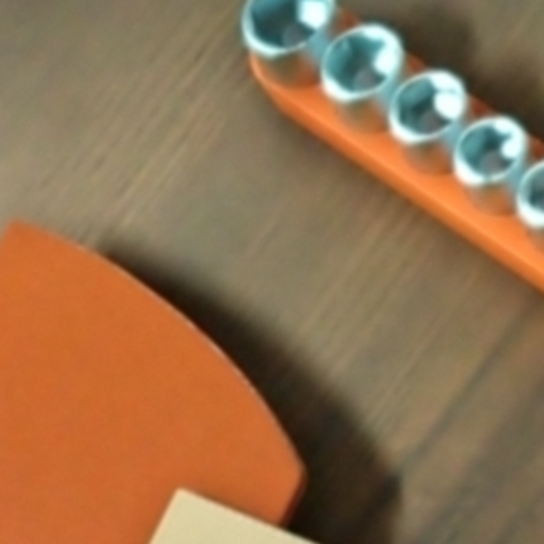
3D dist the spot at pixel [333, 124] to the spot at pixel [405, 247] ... 2.3 cm
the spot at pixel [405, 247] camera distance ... 32.9 cm
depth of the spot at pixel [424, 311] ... 32.3 cm
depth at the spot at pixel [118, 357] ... 32.0 cm
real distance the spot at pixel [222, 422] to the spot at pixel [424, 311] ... 3.8 cm
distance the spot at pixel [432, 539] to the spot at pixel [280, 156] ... 7.4 cm
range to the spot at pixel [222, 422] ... 31.0 cm
